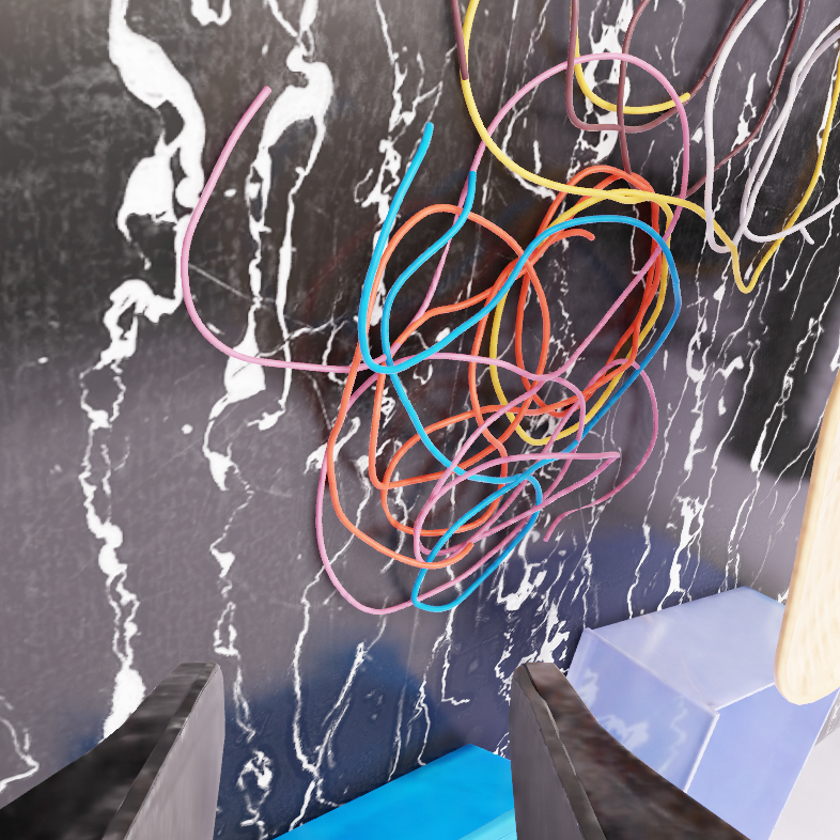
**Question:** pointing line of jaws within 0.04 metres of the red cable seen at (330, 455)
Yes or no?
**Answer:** yes

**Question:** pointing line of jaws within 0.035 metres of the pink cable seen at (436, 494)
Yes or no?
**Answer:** yes

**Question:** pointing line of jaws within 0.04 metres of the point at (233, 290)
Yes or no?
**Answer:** no

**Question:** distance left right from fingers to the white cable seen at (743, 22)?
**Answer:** right 12.0 centimetres

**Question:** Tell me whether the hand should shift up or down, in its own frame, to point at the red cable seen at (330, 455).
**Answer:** up

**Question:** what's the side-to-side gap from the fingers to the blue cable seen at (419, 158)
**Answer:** right 1.0 centimetres

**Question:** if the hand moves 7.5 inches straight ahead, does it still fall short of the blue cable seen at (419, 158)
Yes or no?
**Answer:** no

